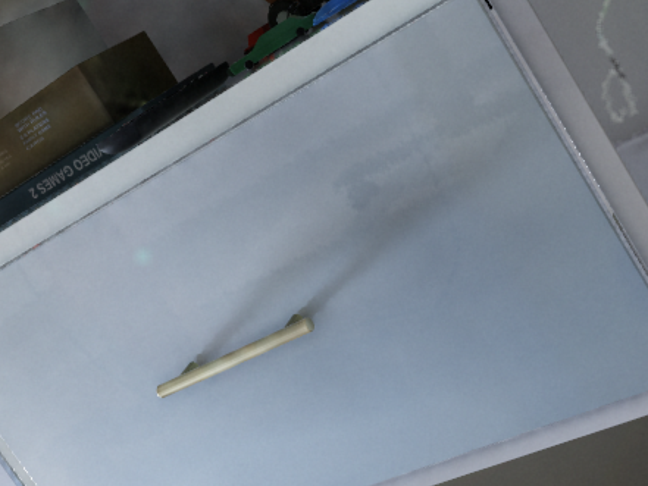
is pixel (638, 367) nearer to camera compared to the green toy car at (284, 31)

Yes.

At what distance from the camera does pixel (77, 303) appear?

77 cm.

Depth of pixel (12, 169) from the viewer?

90 cm.

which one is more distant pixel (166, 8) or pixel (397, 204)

Pixel (166, 8).

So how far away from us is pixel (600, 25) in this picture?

71 cm.

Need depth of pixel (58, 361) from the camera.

80 cm.

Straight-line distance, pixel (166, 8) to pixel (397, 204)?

60 cm.

